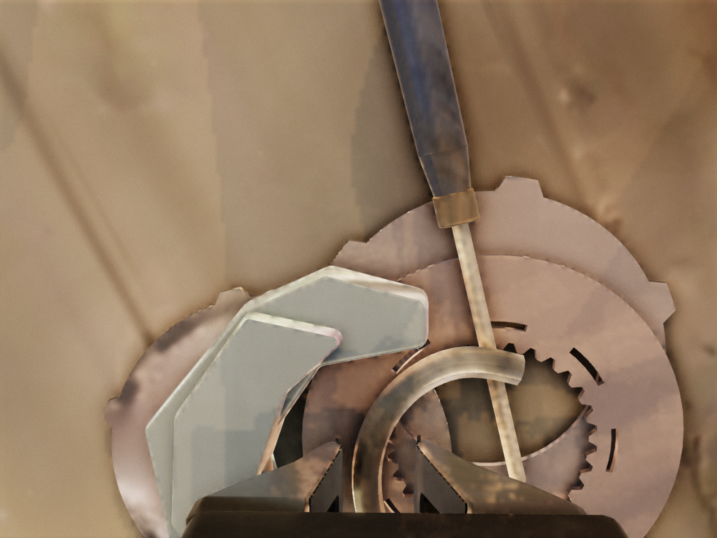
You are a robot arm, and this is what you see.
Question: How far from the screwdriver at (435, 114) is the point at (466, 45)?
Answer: 1.0 in

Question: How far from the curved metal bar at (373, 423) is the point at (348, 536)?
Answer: 3.0 in

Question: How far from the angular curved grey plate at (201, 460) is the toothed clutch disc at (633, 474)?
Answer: 4.8 in

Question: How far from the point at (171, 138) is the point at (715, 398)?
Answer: 6.8 in

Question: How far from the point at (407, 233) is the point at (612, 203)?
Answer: 2.2 in

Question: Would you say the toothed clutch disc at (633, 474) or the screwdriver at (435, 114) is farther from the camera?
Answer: The toothed clutch disc

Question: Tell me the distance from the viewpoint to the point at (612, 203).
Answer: 6.6 in

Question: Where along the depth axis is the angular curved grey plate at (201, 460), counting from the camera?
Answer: 6.2 in

